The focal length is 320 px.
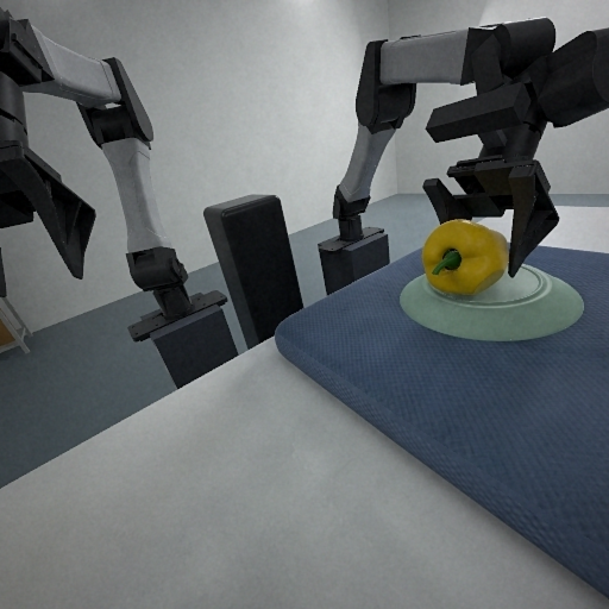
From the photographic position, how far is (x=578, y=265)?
429mm

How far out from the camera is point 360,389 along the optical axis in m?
0.32

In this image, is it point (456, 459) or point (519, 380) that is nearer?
point (456, 459)

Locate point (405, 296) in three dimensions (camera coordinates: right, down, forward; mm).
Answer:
(137, -11, 433)

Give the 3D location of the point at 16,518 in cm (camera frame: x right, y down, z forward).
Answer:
(-28.1, 20.8, 31.0)

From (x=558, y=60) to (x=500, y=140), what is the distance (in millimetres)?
80

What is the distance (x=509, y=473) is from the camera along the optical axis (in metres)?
0.22

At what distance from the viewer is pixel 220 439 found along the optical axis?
0.35 m

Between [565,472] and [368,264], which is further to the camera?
[368,264]

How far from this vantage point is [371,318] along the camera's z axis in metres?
0.41

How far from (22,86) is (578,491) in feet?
2.15

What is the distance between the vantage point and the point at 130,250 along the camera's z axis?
575 mm

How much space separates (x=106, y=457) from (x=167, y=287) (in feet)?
1.12

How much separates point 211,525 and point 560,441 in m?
0.28

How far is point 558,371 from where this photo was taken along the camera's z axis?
27.7 cm

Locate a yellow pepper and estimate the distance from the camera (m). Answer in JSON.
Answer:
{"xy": [452, 252], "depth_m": 0.357}

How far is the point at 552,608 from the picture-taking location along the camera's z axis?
188mm

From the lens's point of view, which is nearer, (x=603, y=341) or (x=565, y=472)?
(x=565, y=472)
